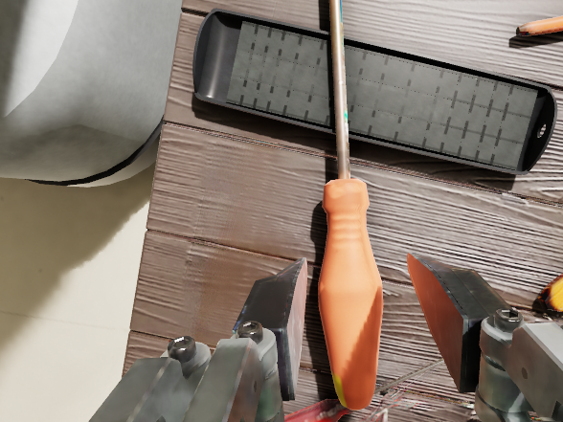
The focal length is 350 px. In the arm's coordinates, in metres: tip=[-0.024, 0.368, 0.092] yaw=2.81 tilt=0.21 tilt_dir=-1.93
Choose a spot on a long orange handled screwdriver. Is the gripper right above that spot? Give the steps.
Long orange handled screwdriver: at (358, 322)
Going straight down, the gripper lands at: (354, 254)
Offset right in the picture ≈ 0.001 m
Offset up in the picture ≈ -0.029 m
Picture right, in the arm's axes = (cos(yaw), sin(yaw)) = (cos(2.81), sin(2.81)) = (-0.946, 0.326)
Picture up, in the arm's axes = (-sin(yaw), cos(yaw)) = (-0.326, -0.946)
Move = offset right · picture right + offset up · picture up = 0.001 · (-0.946, 0.326) + (-0.029) · (-0.326, -0.946) = (0.009, 0.028) m
New position = tip + move = (-0.024, 0.368) + (0.009, 0.028) = (-0.015, 0.396) m
Length of the move = √(0.009² + 0.028²) = 0.029 m
Lined up (within 0.02 m)? 0.029 ≥ 0.02, so no
